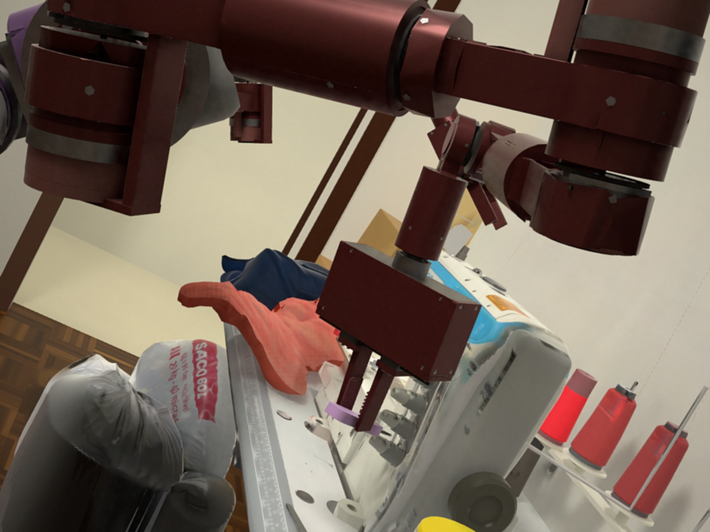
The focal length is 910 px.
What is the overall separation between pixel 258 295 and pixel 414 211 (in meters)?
0.92

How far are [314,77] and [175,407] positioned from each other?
5.053ft

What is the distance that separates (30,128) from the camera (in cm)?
65.5

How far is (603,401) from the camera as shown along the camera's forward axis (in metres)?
1.31

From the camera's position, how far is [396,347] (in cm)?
88.4

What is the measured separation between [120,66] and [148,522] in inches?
54.25

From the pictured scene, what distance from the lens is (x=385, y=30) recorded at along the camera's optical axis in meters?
0.54

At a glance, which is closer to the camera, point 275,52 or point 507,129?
point 275,52

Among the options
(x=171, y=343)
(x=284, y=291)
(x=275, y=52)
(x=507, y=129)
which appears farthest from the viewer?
(x=171, y=343)

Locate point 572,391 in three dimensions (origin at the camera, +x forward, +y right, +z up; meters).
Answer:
(1.388, 0.333, -0.193)

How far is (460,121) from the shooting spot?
2.828 ft

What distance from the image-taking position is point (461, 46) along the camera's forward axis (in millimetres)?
535

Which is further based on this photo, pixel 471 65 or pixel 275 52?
pixel 275 52

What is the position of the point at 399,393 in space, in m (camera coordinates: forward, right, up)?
(1.039, 0.051, -0.146)

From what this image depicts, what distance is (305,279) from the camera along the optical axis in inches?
70.25

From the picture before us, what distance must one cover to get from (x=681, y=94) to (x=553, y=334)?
59.2 centimetres

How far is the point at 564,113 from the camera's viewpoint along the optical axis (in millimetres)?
506
